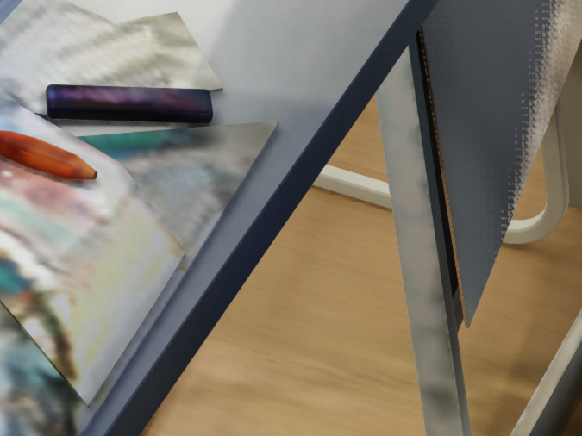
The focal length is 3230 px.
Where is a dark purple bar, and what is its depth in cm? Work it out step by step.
Location: (134, 106)
Edge pixels: (45, 101), (212, 106)
Apparent size = √((212 - 45)² + (106 - 101)²) = 167 px
Actual size ≈ 8.3 cm
Distance from the camera = focal length × actual size / apparent size = 3230 × 8.3 / 167 = 160.5 cm
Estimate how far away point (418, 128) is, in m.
2.25
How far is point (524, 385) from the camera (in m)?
2.60
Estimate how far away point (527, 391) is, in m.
2.60
